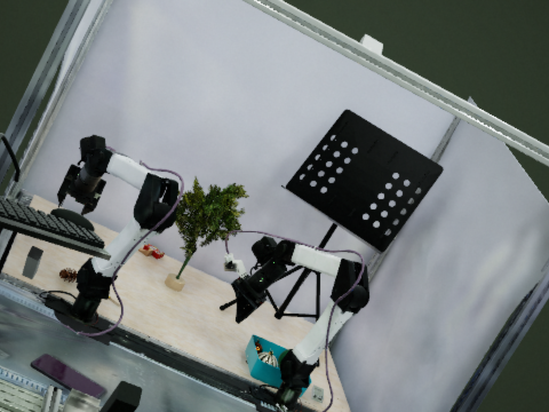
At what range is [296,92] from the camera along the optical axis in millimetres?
3394

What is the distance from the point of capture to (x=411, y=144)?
11.441 feet

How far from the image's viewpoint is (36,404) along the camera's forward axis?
222.4 centimetres

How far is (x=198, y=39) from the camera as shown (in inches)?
130.33

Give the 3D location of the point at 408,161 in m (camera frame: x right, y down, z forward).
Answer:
(0.426, -0.140, 3.232)

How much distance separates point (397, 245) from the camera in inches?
137.69

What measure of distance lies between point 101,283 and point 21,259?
12.73 inches

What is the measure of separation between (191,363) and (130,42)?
109.5cm

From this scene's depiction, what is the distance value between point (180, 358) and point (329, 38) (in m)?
1.012

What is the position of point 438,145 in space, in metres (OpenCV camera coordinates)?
(0.560, -0.205, 3.479)

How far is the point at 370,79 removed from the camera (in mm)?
3405

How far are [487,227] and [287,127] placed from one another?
0.832m

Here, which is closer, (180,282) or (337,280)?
(337,280)

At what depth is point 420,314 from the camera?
305.5 centimetres

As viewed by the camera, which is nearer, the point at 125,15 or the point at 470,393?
the point at 470,393

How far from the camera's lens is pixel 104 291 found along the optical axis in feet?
8.917

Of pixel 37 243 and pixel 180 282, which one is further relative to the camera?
pixel 180 282
